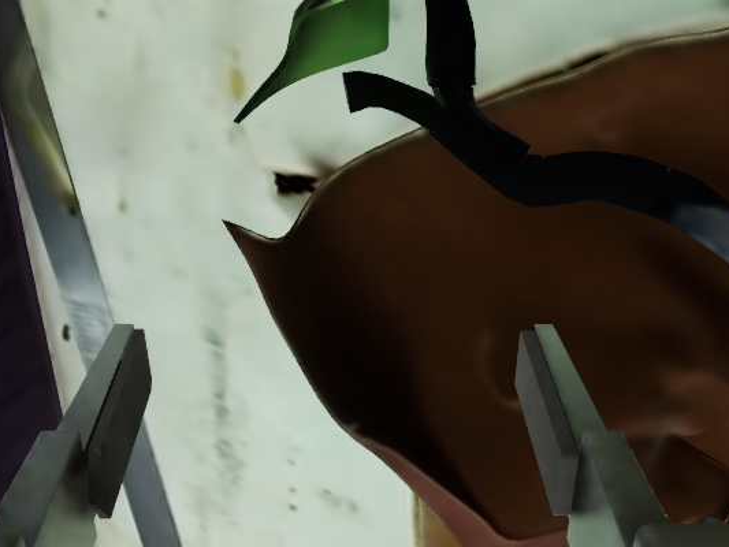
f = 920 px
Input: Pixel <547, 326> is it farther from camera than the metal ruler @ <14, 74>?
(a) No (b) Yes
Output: a
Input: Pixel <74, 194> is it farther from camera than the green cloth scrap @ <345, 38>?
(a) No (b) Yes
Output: b
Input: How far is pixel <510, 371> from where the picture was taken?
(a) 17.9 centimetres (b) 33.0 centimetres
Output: b
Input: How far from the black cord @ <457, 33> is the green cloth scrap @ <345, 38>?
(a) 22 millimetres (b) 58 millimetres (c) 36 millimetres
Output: c
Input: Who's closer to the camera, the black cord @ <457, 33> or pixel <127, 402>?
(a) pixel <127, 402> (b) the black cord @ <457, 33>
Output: a
